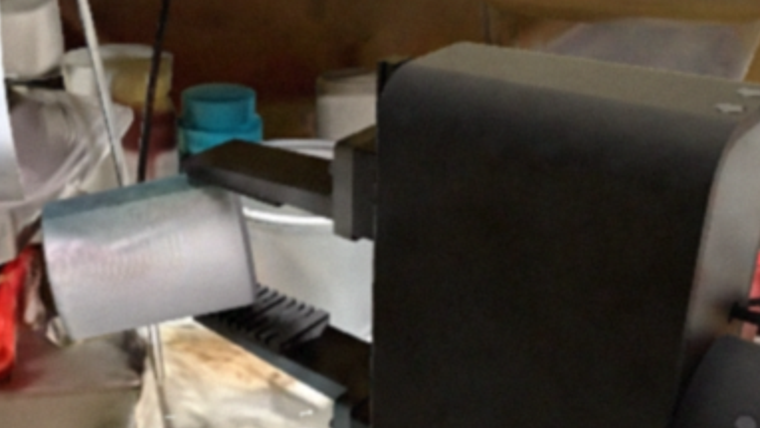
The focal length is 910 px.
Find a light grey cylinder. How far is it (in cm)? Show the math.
Location: (148, 249)
Edges: (48, 273), (248, 232)
Size in pixels = √((248 - 48)² + (273 - 232)²) = 204 px
True size ≈ 5.9 cm
Depth = focal length · true size / size in pixels = 910 · 5.9 / 204 = 26.3 cm
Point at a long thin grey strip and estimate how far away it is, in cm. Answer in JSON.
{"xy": [122, 166], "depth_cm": 38.6}
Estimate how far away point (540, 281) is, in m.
0.189
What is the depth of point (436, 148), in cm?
19.7
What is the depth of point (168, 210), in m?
0.269
